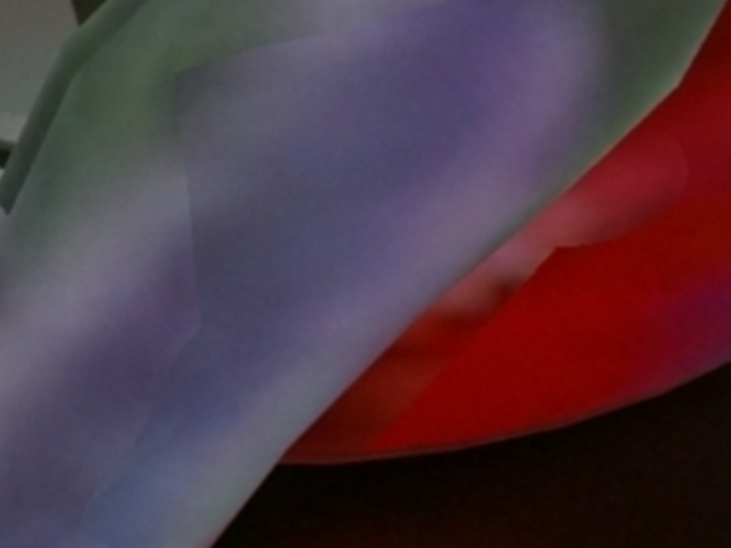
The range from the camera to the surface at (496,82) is 15 centimeters.
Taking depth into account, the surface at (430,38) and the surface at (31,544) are 6 centimeters apart.
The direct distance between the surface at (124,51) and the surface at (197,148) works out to 1 centimeter.
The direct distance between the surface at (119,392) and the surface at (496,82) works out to 5 centimeters.
